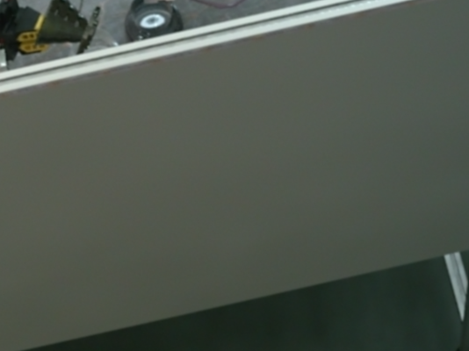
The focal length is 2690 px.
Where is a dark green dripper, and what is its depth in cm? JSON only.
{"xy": [67, 21], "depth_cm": 442.9}
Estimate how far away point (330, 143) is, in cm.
404.9
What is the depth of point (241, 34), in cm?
366.5
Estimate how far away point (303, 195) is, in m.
4.219
